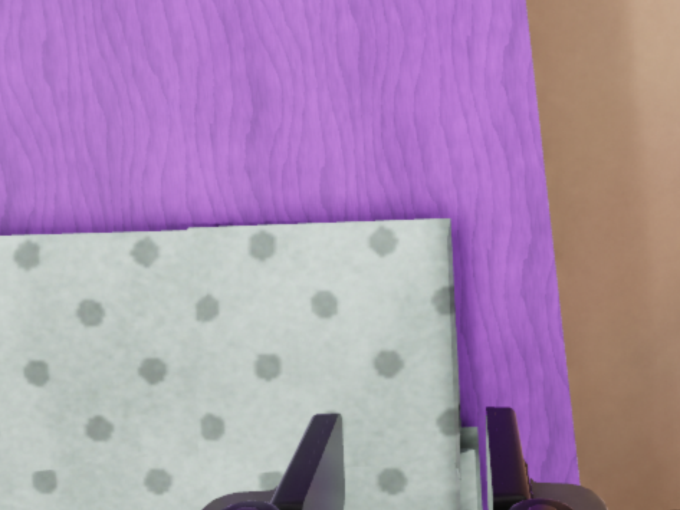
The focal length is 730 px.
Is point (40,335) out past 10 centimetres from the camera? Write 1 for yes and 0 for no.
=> 1
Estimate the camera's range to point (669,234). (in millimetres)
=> Around 279 millimetres.
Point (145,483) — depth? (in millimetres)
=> It's roughly 240 millimetres from the lens.
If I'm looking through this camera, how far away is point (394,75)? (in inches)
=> Looks like 8.3 inches.
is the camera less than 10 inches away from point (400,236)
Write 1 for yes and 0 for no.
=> 1
